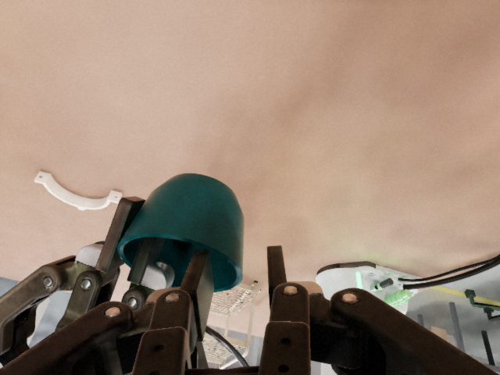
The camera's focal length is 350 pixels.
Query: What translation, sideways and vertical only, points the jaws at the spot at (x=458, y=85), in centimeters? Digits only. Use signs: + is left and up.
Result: -22.8, 8.6
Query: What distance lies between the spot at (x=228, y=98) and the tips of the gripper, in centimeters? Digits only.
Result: 32.0
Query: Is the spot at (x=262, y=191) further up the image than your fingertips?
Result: yes
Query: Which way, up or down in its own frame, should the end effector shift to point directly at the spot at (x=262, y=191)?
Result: down
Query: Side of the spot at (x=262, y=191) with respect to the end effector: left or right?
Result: right
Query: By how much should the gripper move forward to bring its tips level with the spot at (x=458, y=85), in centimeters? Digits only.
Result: 26.1
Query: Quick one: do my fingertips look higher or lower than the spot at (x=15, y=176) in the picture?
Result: lower
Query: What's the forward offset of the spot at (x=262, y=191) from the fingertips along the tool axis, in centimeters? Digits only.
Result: 42.4
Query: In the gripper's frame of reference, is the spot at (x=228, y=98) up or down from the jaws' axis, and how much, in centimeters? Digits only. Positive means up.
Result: 7.1
